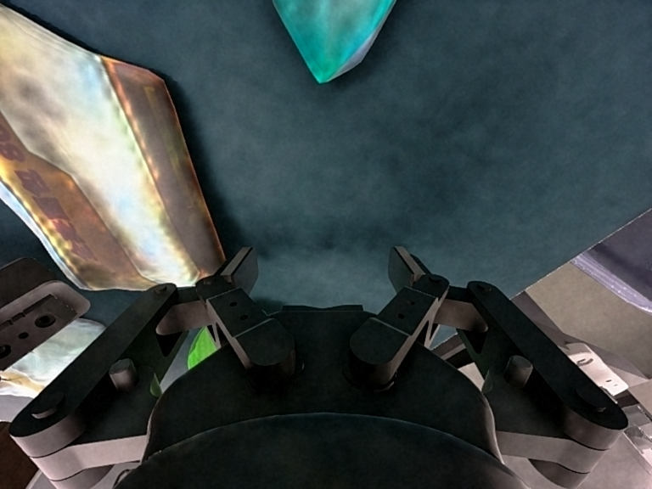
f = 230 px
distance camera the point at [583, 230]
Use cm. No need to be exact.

About 16 centimetres.

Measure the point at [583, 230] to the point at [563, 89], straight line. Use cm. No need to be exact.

Around 10 centimetres.

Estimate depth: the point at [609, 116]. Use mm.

The depth is 113 millimetres.

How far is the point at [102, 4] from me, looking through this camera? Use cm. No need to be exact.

Looks like 9 centimetres.

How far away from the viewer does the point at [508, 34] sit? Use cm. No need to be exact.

9 centimetres, roughly.

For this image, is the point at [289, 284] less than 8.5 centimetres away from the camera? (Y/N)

N

